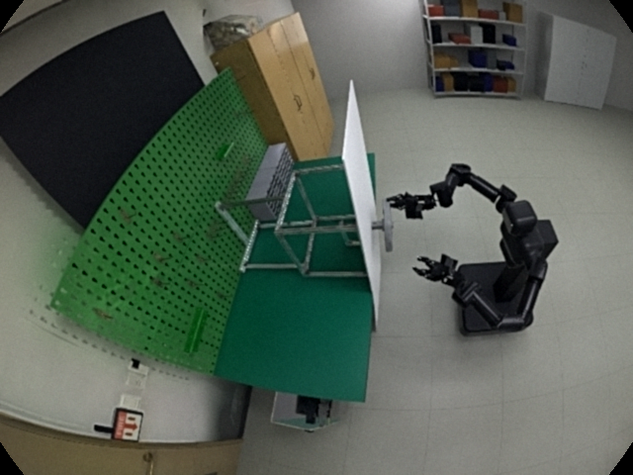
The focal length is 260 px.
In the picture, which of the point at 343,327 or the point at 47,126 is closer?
the point at 47,126

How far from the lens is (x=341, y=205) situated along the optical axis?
1783mm

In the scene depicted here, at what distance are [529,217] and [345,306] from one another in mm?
1036

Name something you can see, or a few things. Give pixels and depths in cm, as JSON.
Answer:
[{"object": "gray spoked wheel", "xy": [388, 244], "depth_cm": 126.8}]

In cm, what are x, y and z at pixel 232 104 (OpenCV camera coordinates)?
(-58.8, -93.6, 159.9)

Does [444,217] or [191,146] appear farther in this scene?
[444,217]

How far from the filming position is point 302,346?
1.278m

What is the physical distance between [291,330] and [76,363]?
1.118m

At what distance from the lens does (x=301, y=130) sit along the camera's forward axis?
98.38 inches

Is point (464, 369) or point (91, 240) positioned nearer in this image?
point (91, 240)

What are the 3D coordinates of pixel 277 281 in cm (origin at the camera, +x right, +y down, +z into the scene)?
(-23.9, 26.9, 155.9)

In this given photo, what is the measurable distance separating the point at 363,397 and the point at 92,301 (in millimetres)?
1222

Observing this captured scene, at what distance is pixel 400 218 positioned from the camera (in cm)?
261.7

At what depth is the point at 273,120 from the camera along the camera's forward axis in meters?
2.074

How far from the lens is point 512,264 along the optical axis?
113.8 cm

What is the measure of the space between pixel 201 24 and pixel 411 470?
3.726 meters

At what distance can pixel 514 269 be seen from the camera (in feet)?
4.225

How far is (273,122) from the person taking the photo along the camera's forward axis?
209.0 cm
